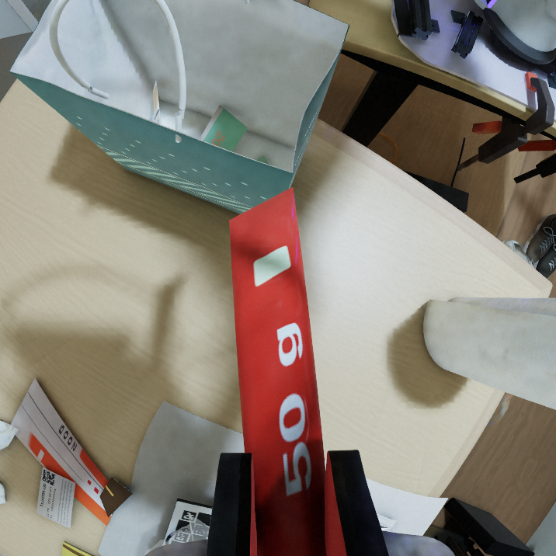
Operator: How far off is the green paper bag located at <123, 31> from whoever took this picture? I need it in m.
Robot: Depth: 0.294 meters.
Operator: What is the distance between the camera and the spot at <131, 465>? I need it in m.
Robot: The spot at <131, 465> sits about 0.449 meters away.
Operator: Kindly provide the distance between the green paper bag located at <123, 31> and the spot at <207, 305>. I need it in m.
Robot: Around 0.325 meters, point to point.
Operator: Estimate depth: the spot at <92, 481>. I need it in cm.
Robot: The camera is 43.7 centimeters from the spot at <92, 481>.
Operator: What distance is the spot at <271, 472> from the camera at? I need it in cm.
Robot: 8.4 centimeters, roughly.
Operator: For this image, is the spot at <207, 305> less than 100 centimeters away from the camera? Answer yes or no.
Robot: Yes.
